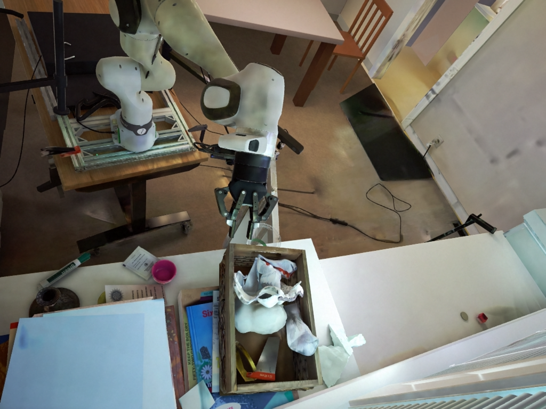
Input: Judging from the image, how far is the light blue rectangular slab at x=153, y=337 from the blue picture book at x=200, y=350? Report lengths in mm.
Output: roughly 124 mm
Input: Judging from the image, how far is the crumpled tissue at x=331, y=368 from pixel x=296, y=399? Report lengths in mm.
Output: roughly 140 mm
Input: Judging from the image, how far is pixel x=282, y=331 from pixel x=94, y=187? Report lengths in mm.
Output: roughly 992 mm
